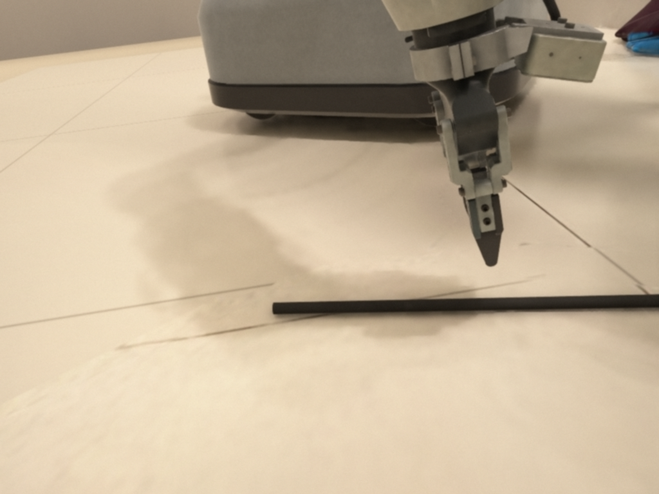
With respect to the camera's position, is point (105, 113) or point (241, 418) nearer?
point (241, 418)

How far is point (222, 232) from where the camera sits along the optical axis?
577 mm

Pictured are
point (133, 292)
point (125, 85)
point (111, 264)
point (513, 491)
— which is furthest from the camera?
point (125, 85)

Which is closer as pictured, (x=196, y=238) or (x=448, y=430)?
(x=448, y=430)

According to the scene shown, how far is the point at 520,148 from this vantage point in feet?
2.36

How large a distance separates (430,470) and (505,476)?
1.57 inches

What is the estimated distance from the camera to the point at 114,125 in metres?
1.13

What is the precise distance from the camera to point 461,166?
0.32 meters

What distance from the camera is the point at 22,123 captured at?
1.26 metres

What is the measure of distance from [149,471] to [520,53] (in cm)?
32.9

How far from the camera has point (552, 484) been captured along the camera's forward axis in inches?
10.40

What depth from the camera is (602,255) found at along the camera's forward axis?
45.2cm

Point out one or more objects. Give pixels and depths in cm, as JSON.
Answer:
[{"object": "black rod", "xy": [557, 305], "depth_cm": 38.7}]

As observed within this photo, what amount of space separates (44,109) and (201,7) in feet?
2.54

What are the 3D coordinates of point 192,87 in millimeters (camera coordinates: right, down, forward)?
(-405, -471, 1472)

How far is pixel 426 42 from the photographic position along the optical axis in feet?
0.97

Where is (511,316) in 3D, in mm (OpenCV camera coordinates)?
(142, 54, 389)

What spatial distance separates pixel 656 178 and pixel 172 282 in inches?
21.88
